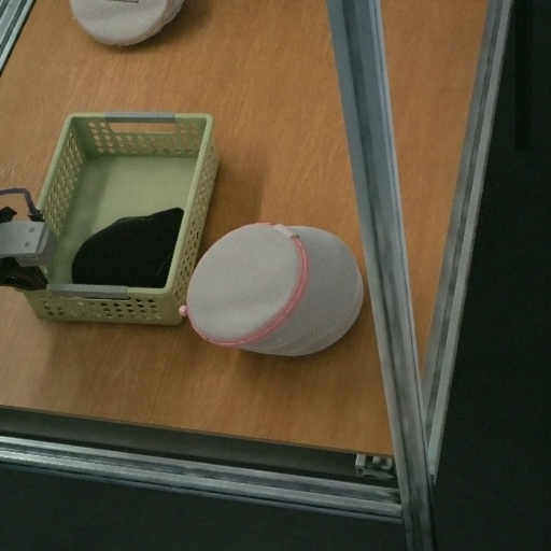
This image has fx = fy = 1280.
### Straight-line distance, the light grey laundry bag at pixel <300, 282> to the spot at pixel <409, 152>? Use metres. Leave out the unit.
0.35

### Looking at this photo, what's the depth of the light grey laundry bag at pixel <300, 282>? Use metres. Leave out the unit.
1.45

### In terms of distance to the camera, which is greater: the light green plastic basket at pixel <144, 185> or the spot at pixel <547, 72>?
spot at pixel <547, 72>

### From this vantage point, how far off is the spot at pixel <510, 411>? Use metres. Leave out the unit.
2.32

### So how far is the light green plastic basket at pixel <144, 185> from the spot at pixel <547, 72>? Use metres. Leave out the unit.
1.35

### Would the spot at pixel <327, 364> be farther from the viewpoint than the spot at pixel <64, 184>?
no

